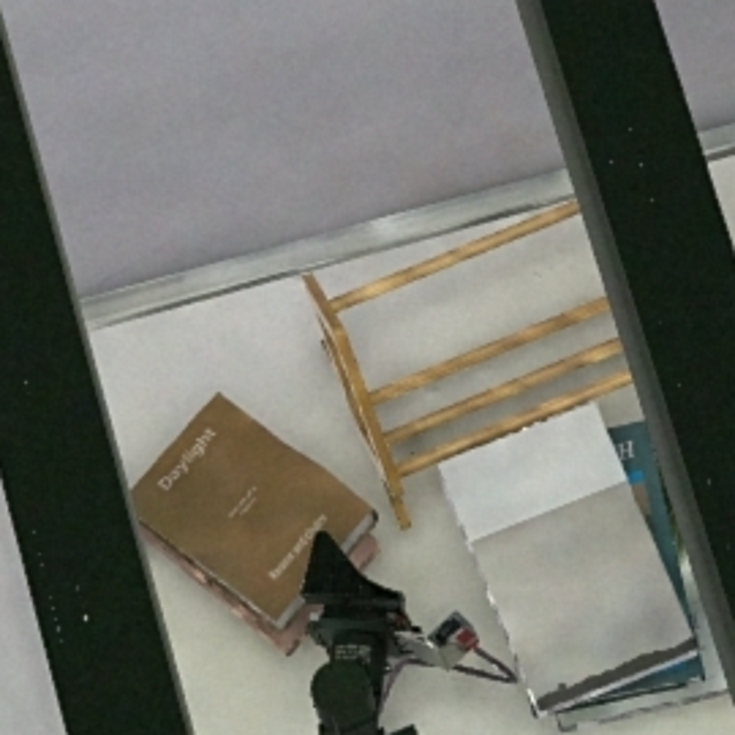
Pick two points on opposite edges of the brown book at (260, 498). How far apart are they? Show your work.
True size ≈ 15.4 cm
Edges: (201, 572), (297, 452)
Size in the image = sqrt((297 - 201)^2 + (572 - 452)^2) = 154 px
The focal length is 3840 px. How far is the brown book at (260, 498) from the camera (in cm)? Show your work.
Depth = focal length * true size / size in the image = 3840 * 15.4 / 154 = 384.0 cm
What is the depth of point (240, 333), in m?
3.980
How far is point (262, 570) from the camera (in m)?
3.802
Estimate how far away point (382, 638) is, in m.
3.739
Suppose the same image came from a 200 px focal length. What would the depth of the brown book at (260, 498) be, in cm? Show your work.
Depth = focal length * true size / size in the image = 200 * 15.4 / 154 = 20.0 cm
